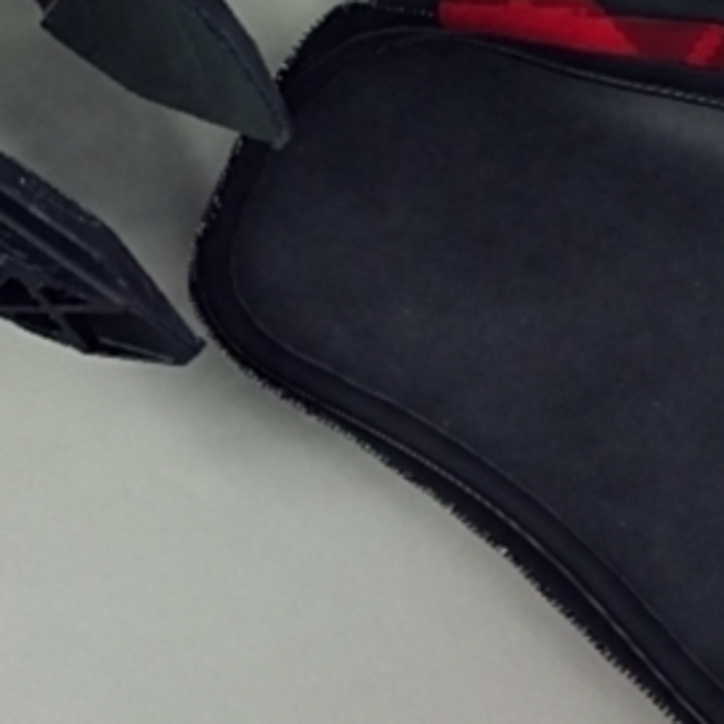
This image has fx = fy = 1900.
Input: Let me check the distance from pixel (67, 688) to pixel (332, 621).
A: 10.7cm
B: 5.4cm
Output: B
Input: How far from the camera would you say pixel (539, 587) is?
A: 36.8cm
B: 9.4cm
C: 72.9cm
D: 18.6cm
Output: A
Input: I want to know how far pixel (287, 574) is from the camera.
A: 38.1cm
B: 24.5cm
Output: A
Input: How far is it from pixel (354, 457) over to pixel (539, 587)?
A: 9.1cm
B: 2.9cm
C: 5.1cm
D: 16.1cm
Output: C
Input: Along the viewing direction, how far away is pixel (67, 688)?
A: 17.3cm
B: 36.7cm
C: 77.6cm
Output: B
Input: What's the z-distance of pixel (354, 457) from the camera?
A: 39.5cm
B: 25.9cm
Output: A
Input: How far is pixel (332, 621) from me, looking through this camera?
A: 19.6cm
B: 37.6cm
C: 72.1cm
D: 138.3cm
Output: B
